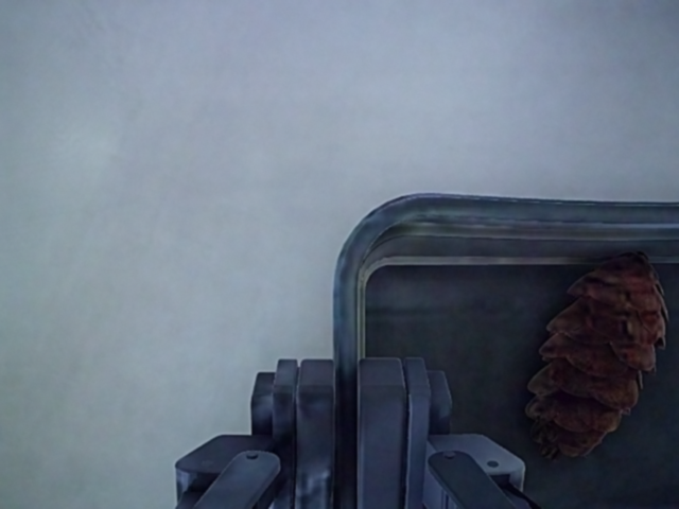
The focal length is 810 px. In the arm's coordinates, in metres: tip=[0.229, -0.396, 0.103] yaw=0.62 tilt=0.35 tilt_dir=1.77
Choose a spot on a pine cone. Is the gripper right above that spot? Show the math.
Pine cone: at (595, 339)
Going straight down, the gripper lands at: (318, 375)
Error right in the picture ≈ 0.075 m
Error up in the picture ≈ 0.015 m
Picture right, in the arm's axes = (cos(yaw), sin(yaw)) = (cos(0.62), sin(0.62)) = (0.814, 0.581)
Picture up, in the arm's axes = (-sin(yaw), cos(yaw)) = (-0.581, 0.814)
Move = error right * picture right + error up * picture up = 0.075 * (0.814, 0.581) + 0.015 * (-0.581, 0.814) = (0.052, 0.056) m
New position = tip + move = (0.229, -0.396) + (0.052, 0.056) = (0.281, -0.340) m
Distance to move = sqrt(0.052^2 + 0.056^2) = 0.076 m
Lined up (within 0.02 m)? 0.076 >= 0.02, so no
